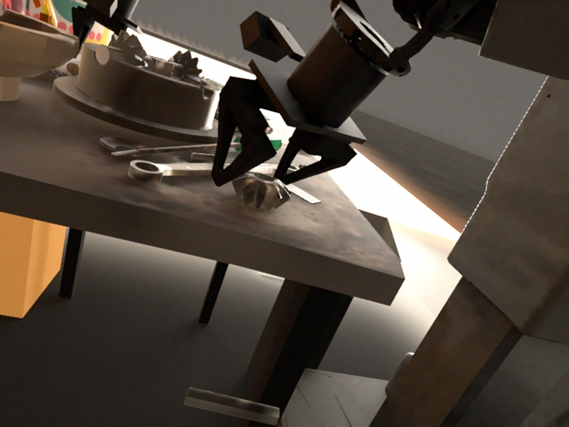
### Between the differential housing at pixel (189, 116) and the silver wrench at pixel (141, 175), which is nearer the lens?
the silver wrench

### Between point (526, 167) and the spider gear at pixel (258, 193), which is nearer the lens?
the spider gear at pixel (258, 193)

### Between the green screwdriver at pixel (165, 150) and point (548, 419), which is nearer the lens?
the green screwdriver at pixel (165, 150)

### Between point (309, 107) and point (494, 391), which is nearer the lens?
point (309, 107)

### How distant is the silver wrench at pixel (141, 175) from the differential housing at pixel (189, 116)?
roughly 157 mm

